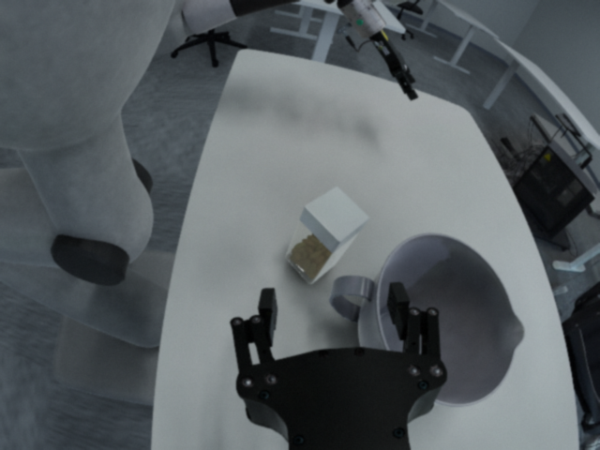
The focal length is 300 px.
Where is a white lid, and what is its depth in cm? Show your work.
Location: (339, 223)
Endpoints: (316, 199), (352, 237)
Apparent size = √((352 − 316)² + (237 − 199)²) = 52 px
True size ≈ 6.0 cm
Depth = focal length × true size / apparent size = 300 × 6.0 / 52 = 34.6 cm
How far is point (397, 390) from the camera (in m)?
0.10
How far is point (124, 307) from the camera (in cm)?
56.9
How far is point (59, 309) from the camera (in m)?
0.47
